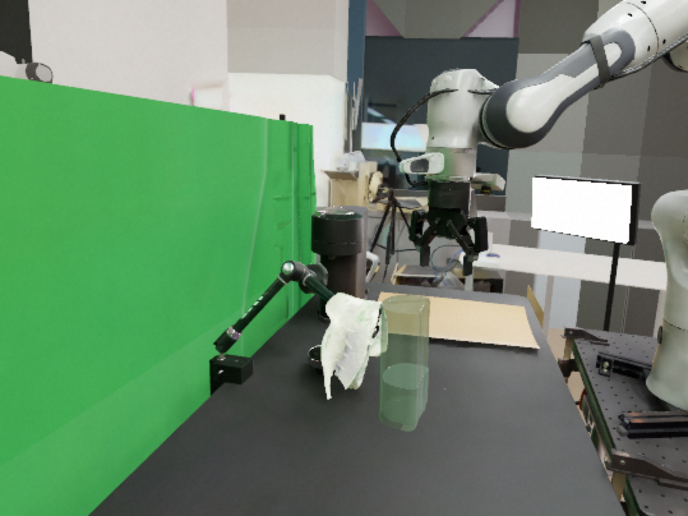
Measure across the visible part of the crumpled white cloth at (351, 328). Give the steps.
Actual size ≈ 16.8 cm
Endpoints: (349, 388), (353, 296)
Size in the image = √((353 - 349)² + (388 - 296)²) = 92 px
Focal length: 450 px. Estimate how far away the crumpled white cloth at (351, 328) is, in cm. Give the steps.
Distance from the camera = focal length × actual size / size in the image = 450 × 16.8 / 92 = 82.2 cm
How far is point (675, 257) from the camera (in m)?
0.84
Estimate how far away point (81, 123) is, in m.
0.65
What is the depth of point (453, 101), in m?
0.72
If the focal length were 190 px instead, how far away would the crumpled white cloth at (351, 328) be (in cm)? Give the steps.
Distance from the camera = focal length × actual size / size in the image = 190 × 16.8 / 92 = 34.7 cm
